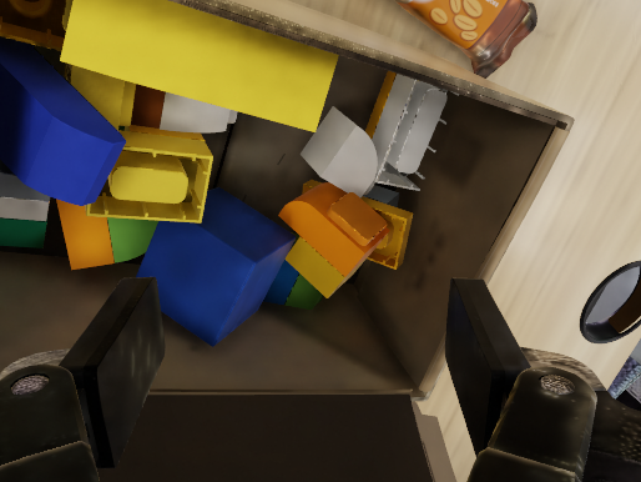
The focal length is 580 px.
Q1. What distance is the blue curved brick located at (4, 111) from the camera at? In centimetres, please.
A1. 20.3 centimeters

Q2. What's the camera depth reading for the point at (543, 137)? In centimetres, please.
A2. 25.2 centimeters

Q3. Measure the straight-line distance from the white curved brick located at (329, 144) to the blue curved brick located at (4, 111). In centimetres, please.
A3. 15.3 centimeters

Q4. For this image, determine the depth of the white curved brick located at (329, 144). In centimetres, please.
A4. 30.3 centimeters

